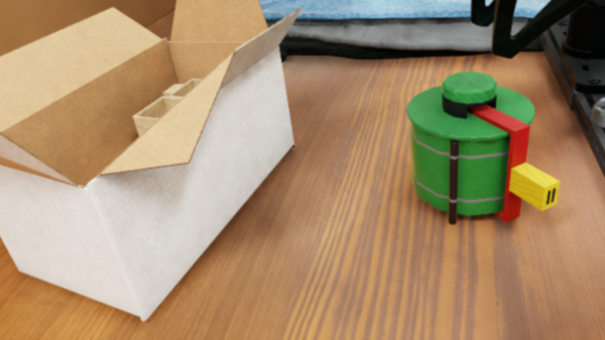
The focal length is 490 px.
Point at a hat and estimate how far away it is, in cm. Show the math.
Pixel: (445, 110)
Edge pixels: (407, 106), (533, 106)
Size in the image = 533 - 407 = 126 px
Real size ~ 9.4 cm
Distance = focal length * real size / size in the image = 490 * 9.4 / 126 = 36.6 cm
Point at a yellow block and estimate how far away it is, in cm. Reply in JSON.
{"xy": [539, 194], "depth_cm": 33.7}
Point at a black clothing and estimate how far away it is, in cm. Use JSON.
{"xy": [296, 51], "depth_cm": 77.9}
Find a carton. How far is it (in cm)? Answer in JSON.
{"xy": [69, 172], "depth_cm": 44.6}
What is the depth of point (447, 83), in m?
0.378
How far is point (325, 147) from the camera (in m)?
0.523
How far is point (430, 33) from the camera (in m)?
0.710
